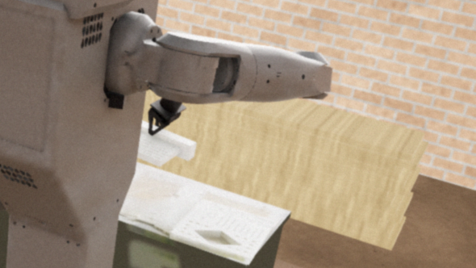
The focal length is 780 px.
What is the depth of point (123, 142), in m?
1.59
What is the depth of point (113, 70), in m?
1.41
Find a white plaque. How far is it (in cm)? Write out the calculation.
Position in the image: (241, 224)
Endpoints: (183, 216), (262, 243)
Apparent span = sqrt((262 - 183)**2 + (243 - 216)**2) = 83 px
Real span ~ 22.6 cm
Distance from the camera = focal length * real span / apparent span = 780 * 22.6 / 83 = 212.4 cm
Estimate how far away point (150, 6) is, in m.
1.52
